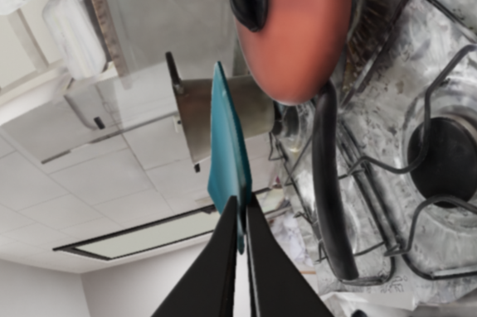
fingertip proximity the silver stovetop foil @ (326,279) or the frying pan @ (329,201):
frying pan
the stove grate @ (450,67) left or right of hand:
right
end effector to the stove grate @ (450,67) axial (centimeters):
4.2
